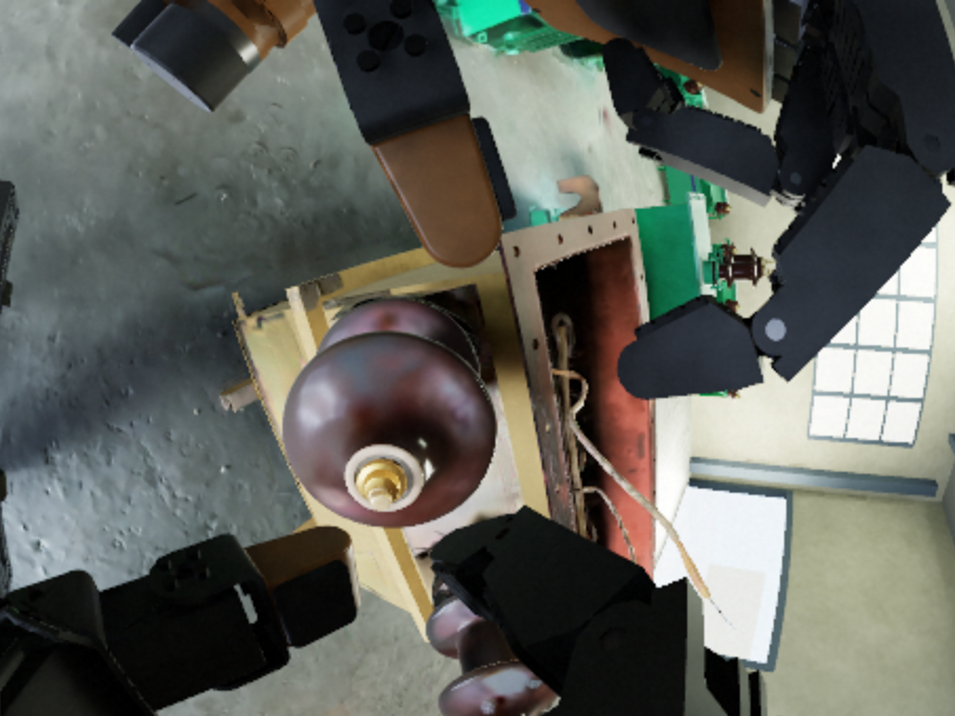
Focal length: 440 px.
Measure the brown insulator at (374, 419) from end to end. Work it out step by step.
True size ~ 12.9 cm
Edge pixels: (284, 451), (482, 383)
Size in the image = sqrt((482 - 284)**2 + (451 - 383)**2) = 209 px
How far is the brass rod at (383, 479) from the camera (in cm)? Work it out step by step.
True size ~ 2.6 cm
Edge pixels: (356, 477), (406, 481)
Size in the image = sqrt((406 - 356)**2 + (481 - 477)**2) = 50 px
Distance from the camera = focal length * true size / size in the image = 440 * 2.6 / 50 = 22.9 cm
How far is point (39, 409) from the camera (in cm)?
57.6
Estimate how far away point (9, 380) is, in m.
0.519
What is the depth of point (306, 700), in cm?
111.0
